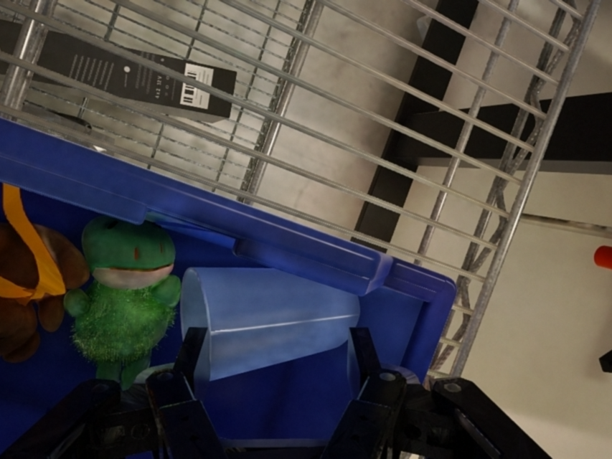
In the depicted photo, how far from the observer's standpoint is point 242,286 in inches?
8.91

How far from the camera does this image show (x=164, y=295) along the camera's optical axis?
0.727ft

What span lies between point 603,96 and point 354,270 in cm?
60.5

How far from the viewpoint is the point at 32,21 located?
222 millimetres

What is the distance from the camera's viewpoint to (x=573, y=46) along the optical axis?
315 mm

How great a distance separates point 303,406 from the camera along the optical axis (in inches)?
10.38

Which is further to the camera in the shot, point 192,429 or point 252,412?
point 252,412

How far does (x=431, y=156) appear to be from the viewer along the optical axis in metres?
0.89

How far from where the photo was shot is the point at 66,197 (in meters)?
0.11

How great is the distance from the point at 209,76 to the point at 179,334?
51.6 centimetres

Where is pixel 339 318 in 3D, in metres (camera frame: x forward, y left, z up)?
(0.243, -0.015, -0.040)

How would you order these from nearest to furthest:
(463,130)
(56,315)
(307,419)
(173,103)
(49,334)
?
1. (56,315)
2. (49,334)
3. (307,419)
4. (463,130)
5. (173,103)

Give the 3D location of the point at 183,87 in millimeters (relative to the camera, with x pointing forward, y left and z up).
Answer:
(695, 157, 182)

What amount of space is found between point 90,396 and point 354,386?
89 mm

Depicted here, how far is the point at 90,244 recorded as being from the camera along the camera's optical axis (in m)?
0.22

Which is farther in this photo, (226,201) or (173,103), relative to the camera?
(173,103)

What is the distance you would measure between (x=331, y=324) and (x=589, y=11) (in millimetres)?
232

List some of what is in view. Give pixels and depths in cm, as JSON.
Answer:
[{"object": "green frog toy", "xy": [120, 253], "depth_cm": 21.3}]
